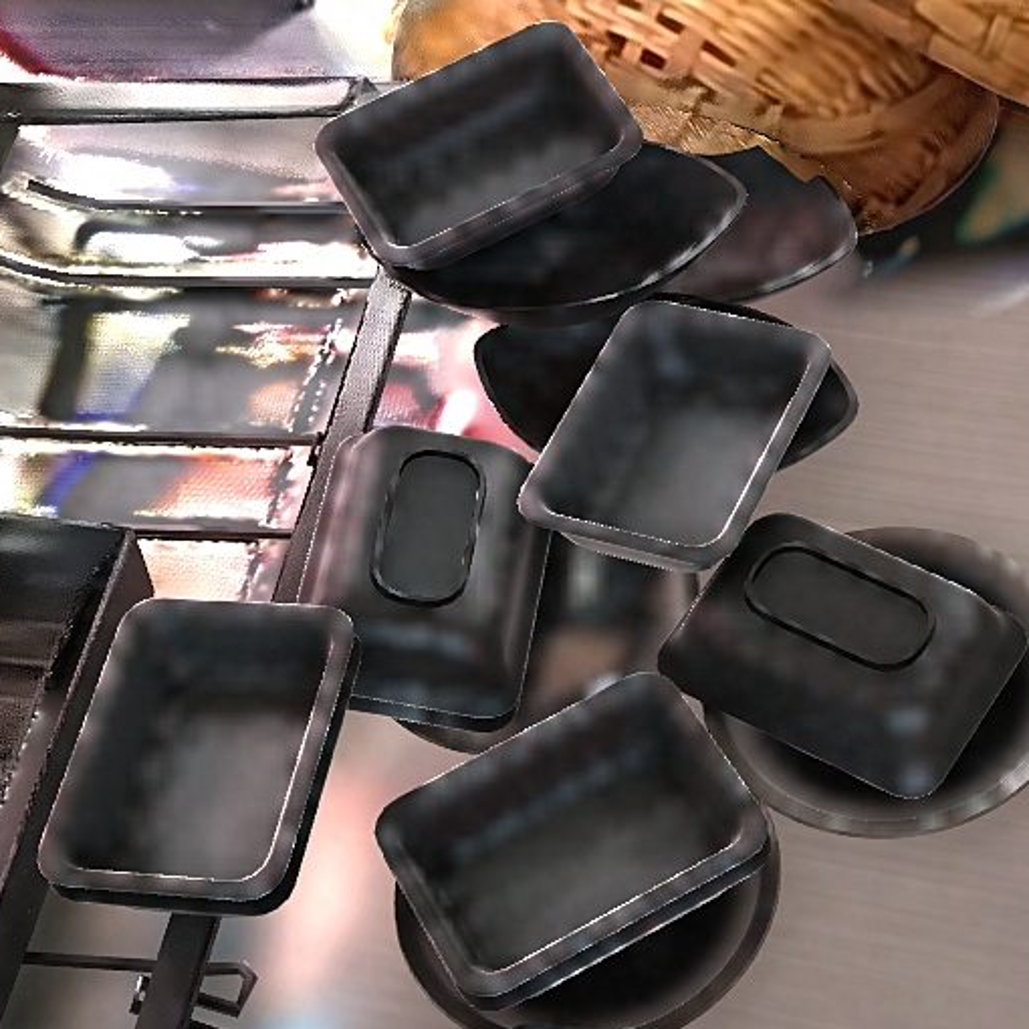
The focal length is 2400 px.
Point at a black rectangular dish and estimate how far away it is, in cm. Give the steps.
Position in the image: (557, 138)
Edges: (349, 211), (611, 84)
Apparent size = sqrt((611 - 349)^2 + (211 - 84)^2) = 291 px
Real size ≈ 9.2 cm
Depth = focal length * real size / apparent size = 2400 * 9.2 / 291 = 75.9 cm
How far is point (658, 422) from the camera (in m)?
0.74
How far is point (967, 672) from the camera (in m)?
0.67
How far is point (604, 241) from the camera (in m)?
0.78
